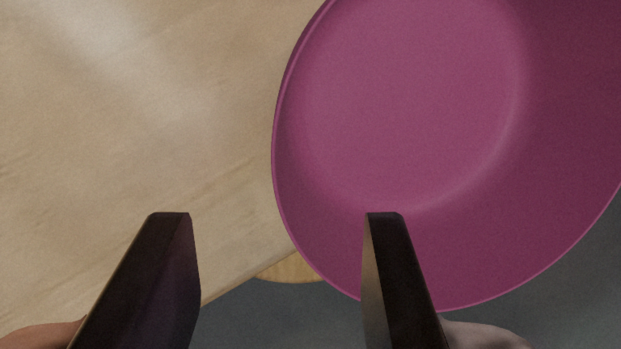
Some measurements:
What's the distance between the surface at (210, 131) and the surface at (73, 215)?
around 56 millimetres
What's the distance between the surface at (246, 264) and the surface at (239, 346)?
around 1416 millimetres
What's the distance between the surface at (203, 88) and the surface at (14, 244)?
around 85 millimetres
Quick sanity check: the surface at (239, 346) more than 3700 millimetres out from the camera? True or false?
false
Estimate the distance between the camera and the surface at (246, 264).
around 199 millimetres
